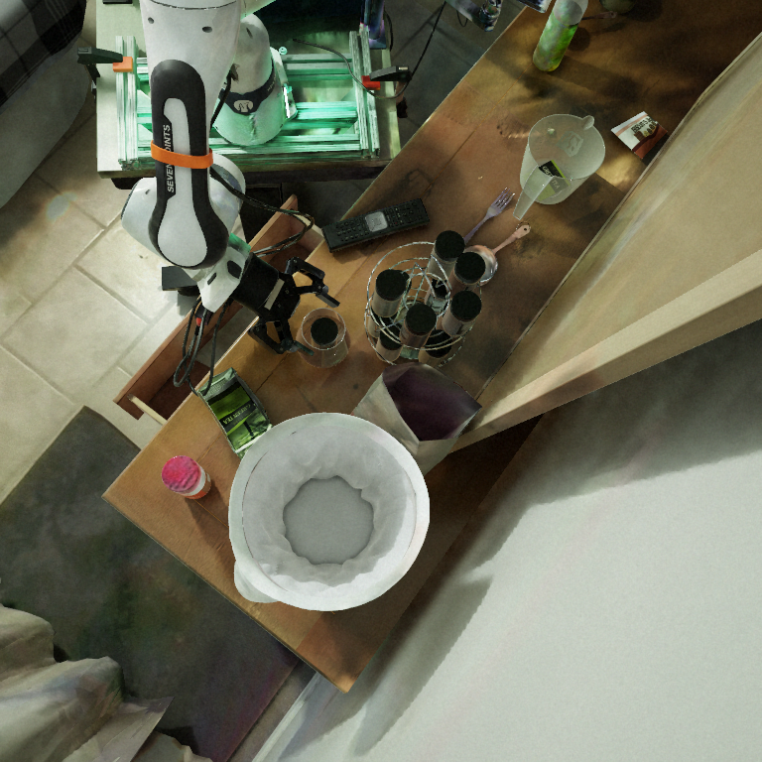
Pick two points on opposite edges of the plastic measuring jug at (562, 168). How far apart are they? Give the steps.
Physical size ≈ 12.6 cm
Edge pixels: (522, 162), (591, 174)
Size in pixels = √((591 - 522)² + (174 - 162)²) = 70 px
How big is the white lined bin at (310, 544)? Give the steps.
Physical size ≈ 24.1 cm
Edge pixels: (229, 511), (429, 511)
Size in pixels = 429 - 229 = 200 px
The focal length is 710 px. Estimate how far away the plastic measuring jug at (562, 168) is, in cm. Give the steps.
Depth = focal length · physical size / size in pixels = 710 · 12.6 / 70 = 127.8 cm
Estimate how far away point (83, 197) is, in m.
2.207
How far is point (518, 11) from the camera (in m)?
2.507
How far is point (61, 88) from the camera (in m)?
2.103
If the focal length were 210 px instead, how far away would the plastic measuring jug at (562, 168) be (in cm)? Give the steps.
Depth = focal length · physical size / size in pixels = 210 · 12.6 / 70 = 37.8 cm
